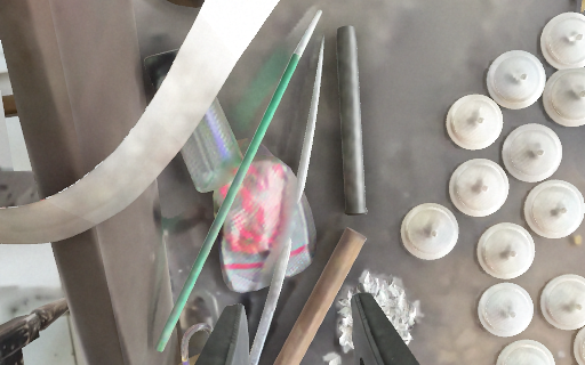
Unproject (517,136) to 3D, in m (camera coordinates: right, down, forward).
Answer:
(0.109, -0.023, 0.177)

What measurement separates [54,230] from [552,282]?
0.219 meters

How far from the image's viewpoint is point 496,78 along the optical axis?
0.174 metres

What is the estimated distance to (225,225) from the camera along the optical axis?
0.171 meters

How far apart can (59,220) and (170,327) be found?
6.4cm

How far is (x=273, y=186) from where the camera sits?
0.170m

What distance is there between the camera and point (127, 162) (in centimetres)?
11.3

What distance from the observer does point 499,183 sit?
0.176m

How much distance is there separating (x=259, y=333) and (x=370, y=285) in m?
0.059

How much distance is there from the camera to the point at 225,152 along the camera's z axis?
168 millimetres

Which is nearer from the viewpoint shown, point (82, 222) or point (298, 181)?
point (82, 222)

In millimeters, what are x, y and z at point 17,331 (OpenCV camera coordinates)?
(-539, 293, 712)

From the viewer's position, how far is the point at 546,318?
7.12 inches

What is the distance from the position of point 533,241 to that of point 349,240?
0.304ft

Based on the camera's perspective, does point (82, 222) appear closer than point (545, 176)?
Yes

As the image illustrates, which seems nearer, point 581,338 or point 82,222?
point 82,222

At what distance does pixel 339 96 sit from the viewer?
17.1 centimetres
